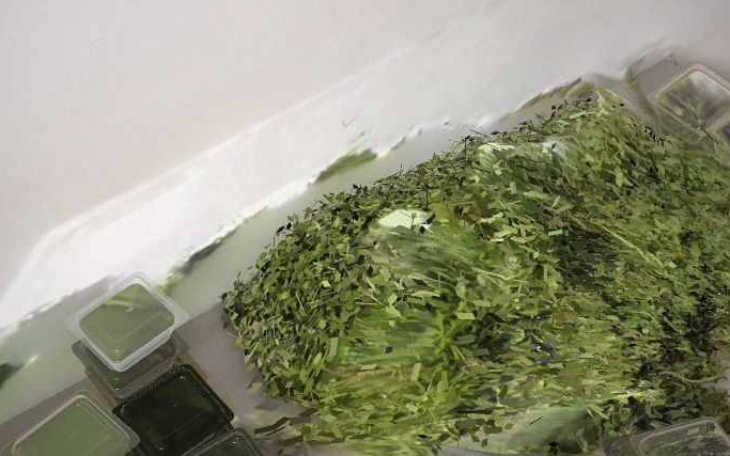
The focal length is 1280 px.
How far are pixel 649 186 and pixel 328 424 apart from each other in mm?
649

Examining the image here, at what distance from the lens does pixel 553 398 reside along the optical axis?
1.738 metres

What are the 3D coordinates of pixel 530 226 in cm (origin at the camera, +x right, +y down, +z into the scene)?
(22.5, -0.1, 173.6)

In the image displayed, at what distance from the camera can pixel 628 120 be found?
2026 millimetres

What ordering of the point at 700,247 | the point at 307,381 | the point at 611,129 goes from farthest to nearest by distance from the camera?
the point at 611,129, the point at 700,247, the point at 307,381

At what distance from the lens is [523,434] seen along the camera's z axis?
1734mm

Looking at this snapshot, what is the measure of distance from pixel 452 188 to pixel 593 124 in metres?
0.314

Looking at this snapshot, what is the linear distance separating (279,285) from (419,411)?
10.62 inches

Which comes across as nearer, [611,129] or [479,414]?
[479,414]

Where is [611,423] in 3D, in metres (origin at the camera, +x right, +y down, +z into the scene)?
(0.337, 0.267, 1.746)

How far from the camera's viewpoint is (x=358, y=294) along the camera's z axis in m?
1.724

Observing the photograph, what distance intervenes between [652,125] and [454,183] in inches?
17.44

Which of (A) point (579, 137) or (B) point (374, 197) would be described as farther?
(A) point (579, 137)

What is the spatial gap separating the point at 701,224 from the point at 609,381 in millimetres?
356

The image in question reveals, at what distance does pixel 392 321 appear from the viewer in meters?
1.685

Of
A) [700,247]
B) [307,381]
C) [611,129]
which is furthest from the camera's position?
[611,129]

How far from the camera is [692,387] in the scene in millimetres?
1806

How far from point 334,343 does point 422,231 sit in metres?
0.196

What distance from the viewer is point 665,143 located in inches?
81.87

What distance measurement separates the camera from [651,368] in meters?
1.760

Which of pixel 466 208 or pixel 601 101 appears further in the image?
pixel 601 101

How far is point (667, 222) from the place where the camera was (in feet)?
6.098

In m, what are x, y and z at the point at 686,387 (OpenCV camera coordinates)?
(0.452, 0.224, 1.795)
